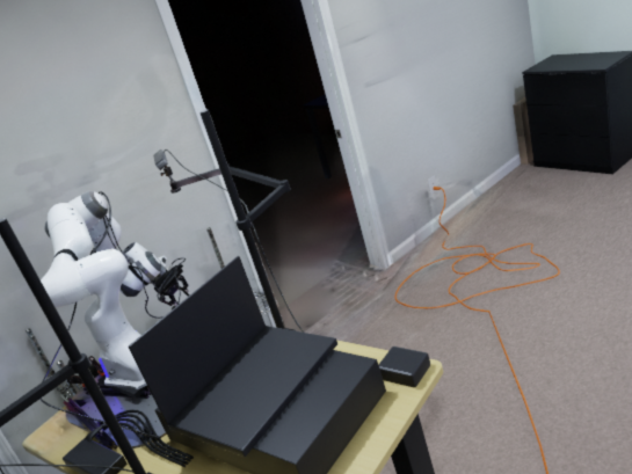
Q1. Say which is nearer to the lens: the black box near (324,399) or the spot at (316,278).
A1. Between the spot at (316,278) and the black box near (324,399), the nearer to the camera turns out to be the black box near (324,399).

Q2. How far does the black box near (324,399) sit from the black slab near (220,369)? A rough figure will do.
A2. The straight-line distance between the black slab near (220,369) and the black box near (324,399) is 0.3 m.

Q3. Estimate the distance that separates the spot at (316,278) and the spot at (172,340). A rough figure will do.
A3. Taking depth into account, the spot at (316,278) and the spot at (172,340) are 2.6 m apart.

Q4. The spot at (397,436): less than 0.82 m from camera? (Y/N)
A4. N

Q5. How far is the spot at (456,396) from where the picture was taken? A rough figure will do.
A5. Looking through the camera, the spot at (456,396) is about 2.7 m away.

